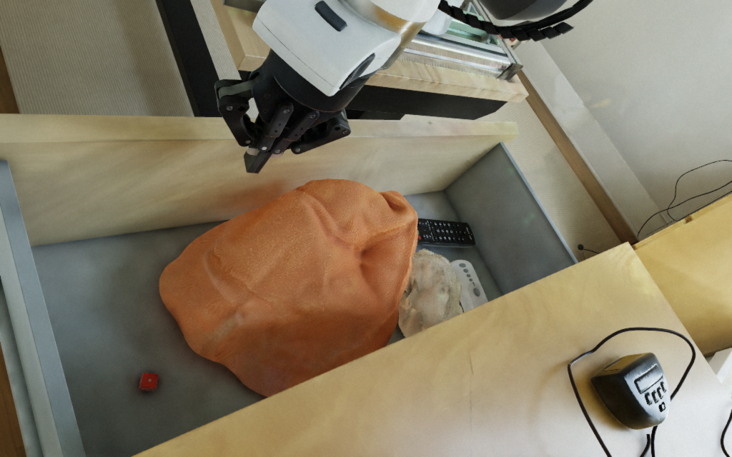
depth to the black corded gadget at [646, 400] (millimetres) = 511
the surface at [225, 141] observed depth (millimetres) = 495
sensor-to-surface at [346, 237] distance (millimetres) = 572
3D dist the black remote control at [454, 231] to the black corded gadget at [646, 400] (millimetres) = 430
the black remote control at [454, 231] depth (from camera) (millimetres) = 880
